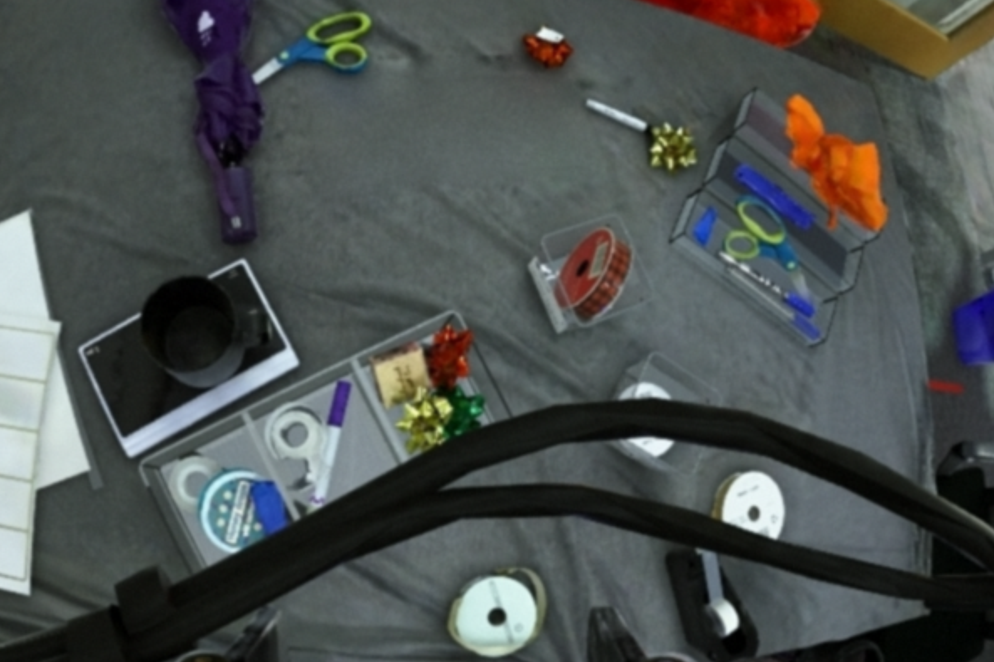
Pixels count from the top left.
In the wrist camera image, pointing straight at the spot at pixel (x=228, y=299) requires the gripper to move up.
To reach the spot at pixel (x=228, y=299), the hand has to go left.
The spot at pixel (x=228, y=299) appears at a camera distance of 50 centimeters.
